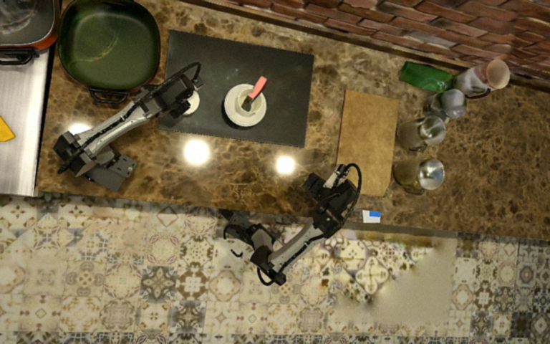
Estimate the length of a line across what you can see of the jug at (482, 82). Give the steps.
Actual size ≈ 14.6 cm
Edge pixels: (476, 65), (487, 94)
Size in the image = √((487 − 476)² + (94 − 65)²) = 31 px
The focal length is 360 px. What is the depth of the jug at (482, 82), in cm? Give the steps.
Distance from the camera = focal length × actual size ÷ size in the image = 360 × 14.6 ÷ 31 = 169.5 cm
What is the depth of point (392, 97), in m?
1.669
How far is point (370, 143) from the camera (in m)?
1.633
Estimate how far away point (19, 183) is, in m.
1.297
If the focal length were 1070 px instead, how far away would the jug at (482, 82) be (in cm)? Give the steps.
Distance from the camera = focal length × actual size ÷ size in the image = 1070 × 14.6 ÷ 31 = 503.9 cm
